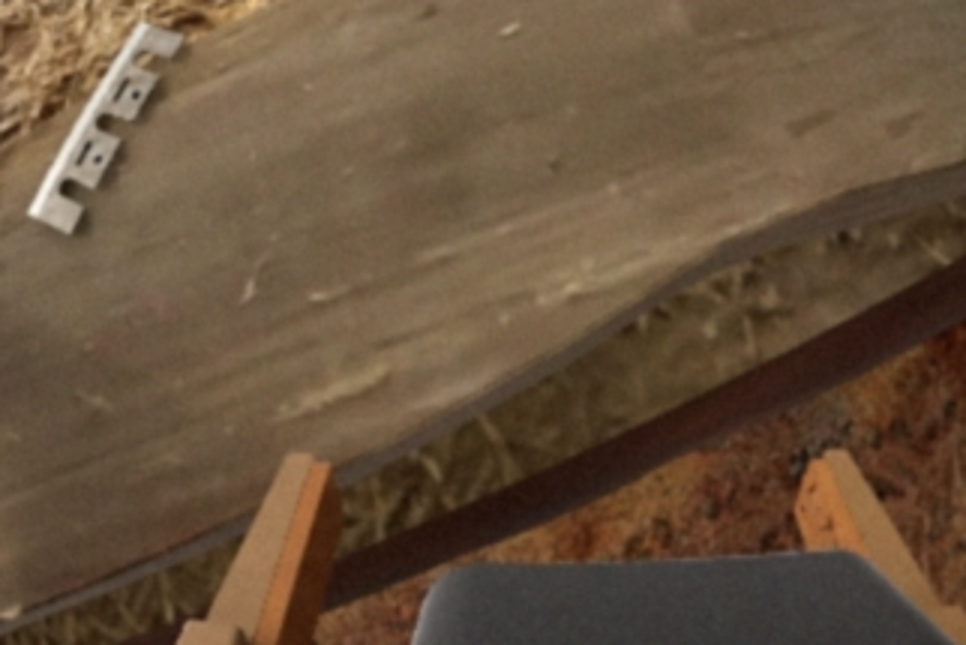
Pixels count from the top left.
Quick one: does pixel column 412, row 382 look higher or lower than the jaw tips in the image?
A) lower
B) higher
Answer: B
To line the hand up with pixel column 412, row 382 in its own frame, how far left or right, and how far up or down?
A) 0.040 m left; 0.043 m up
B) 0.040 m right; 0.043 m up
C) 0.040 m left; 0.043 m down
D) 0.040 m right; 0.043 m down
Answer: C
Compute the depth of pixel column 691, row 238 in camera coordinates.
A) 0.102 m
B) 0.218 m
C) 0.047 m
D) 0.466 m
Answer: B
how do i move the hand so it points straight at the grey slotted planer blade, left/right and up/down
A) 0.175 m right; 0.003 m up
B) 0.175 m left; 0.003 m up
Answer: B
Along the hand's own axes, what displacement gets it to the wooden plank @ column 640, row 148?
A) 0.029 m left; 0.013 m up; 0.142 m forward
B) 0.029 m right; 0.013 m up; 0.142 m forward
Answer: B
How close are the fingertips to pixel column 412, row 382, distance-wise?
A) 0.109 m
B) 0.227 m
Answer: A
